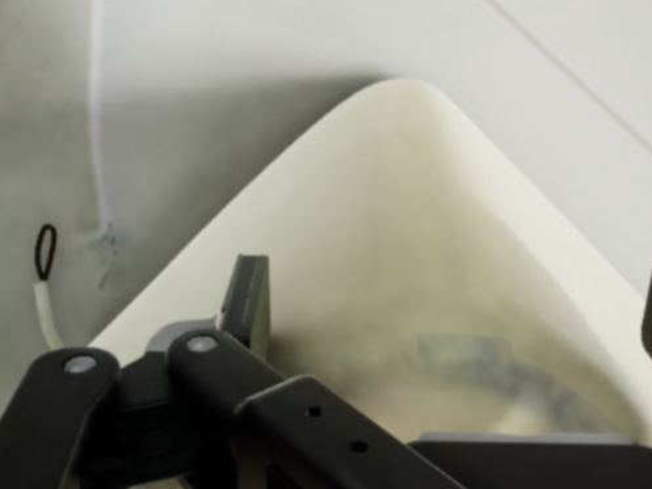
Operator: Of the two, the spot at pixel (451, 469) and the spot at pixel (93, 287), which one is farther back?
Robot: the spot at pixel (93, 287)
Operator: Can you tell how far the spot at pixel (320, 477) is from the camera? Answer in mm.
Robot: 87 millimetres
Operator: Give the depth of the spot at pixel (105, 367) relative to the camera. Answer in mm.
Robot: 113 millimetres
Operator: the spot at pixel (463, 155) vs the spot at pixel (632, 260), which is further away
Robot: the spot at pixel (632, 260)
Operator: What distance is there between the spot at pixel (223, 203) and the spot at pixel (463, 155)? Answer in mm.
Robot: 246 millimetres
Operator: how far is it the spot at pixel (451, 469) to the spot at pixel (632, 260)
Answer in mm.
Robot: 419 millimetres
